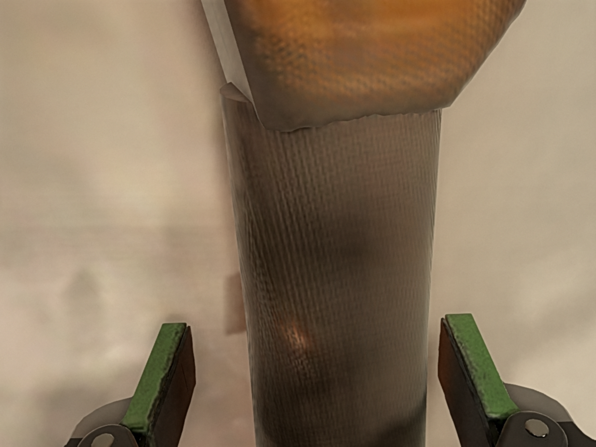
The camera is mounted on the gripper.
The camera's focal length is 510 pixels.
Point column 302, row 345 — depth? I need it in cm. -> Approx. 11 cm
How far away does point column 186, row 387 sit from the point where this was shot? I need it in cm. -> Approx. 14 cm
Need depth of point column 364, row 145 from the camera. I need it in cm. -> Approx. 9 cm
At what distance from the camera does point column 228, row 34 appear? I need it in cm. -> Approx. 9 cm
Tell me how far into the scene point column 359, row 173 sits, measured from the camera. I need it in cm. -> Approx. 9 cm
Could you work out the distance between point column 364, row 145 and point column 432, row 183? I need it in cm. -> Approx. 2 cm
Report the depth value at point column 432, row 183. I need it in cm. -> Approx. 11 cm
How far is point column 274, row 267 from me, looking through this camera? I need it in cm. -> Approx. 11 cm
